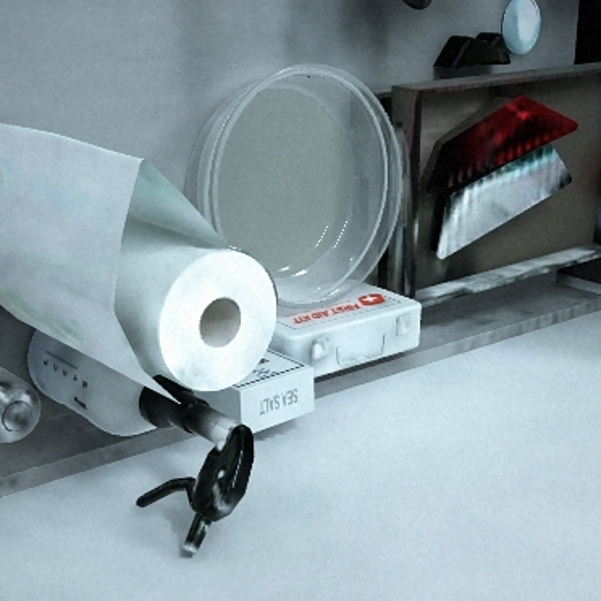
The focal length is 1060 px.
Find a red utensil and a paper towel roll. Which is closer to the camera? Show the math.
Red utensil: pixel (496, 139), depth ~ 128.3 cm
Paper towel roll: pixel (176, 311), depth ~ 79.8 cm
Compare the depths: 79.8 < 128.3
Closer: paper towel roll
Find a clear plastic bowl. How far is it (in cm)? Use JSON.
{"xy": [319, 188], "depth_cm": 120.5}
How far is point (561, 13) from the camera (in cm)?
145.7
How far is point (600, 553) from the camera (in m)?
0.87
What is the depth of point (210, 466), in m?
0.86
